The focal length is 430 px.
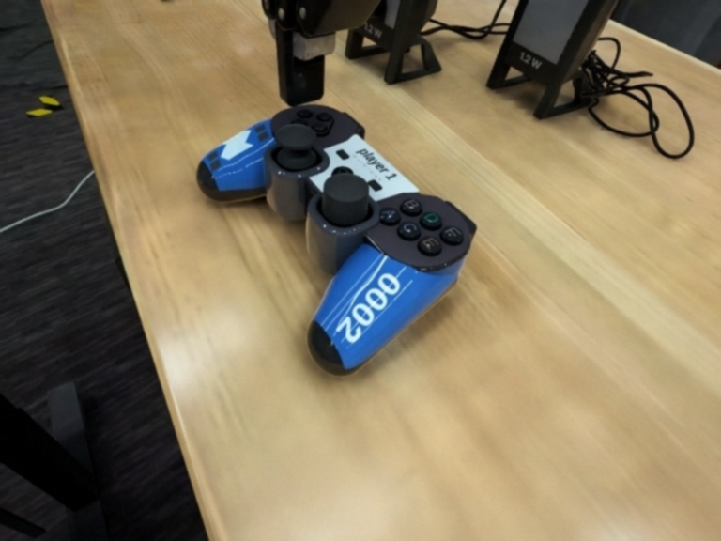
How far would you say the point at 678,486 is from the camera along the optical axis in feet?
0.543

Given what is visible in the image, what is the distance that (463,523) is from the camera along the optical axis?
0.150 metres

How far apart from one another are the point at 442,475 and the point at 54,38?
443 mm

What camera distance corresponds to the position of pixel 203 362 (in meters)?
0.181

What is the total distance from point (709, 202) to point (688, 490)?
8.46 inches

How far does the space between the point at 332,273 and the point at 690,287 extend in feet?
0.651

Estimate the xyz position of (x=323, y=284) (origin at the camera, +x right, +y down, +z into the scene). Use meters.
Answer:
(-0.018, 0.007, 0.215)

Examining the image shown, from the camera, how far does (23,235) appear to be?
1468 mm

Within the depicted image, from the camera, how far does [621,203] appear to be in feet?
0.930

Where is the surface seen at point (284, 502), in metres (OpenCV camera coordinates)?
(-0.026, 0.080, 0.149)

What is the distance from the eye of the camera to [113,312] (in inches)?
51.43

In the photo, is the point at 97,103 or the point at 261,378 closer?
the point at 261,378

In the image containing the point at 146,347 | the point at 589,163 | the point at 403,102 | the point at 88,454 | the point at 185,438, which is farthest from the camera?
the point at 146,347

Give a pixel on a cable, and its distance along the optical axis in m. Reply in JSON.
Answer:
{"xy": [659, 149], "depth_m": 0.328}

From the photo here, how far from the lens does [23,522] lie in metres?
0.356

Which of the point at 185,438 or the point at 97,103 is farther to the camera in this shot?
the point at 97,103

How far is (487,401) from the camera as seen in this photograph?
181 mm

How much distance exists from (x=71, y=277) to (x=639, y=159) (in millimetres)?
1545
